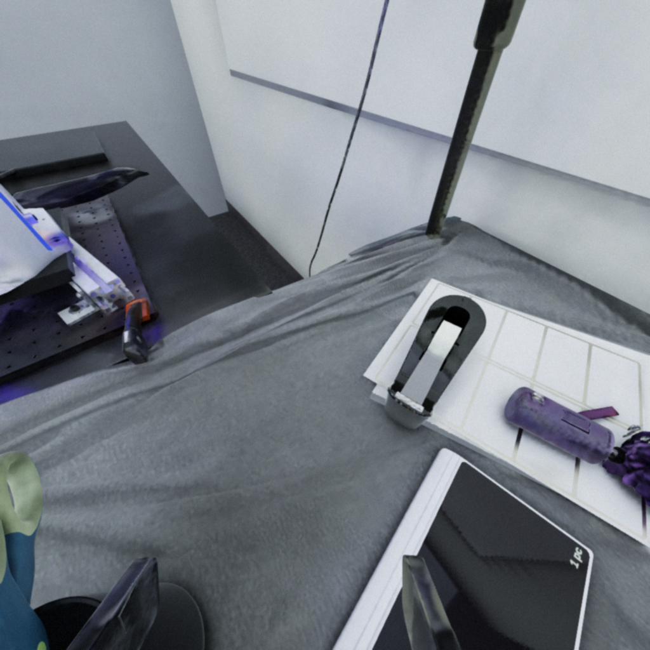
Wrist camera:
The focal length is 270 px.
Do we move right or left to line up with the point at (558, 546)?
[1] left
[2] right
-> 2
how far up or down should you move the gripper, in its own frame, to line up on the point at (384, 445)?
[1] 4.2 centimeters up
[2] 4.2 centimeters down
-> 2
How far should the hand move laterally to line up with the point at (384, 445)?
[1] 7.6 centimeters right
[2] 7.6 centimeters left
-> 1
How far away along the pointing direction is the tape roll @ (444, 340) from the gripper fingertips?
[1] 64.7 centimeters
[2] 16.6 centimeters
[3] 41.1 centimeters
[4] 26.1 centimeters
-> 2
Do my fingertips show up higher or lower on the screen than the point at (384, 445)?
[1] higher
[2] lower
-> 2
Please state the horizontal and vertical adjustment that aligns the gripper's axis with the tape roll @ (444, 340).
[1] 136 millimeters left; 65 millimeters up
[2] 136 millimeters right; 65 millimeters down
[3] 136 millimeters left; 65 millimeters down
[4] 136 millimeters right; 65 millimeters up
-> 4
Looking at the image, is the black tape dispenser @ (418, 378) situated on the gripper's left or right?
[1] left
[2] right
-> 2
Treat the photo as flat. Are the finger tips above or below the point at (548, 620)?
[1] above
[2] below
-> 1
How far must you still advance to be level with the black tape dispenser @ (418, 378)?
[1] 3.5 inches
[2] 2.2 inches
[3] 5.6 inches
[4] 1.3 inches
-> 3
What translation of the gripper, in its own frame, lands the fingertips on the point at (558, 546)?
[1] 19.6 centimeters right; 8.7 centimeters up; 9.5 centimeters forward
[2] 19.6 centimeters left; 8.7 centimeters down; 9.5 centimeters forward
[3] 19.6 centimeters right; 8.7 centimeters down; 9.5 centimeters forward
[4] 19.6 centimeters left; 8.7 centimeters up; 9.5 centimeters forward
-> 3
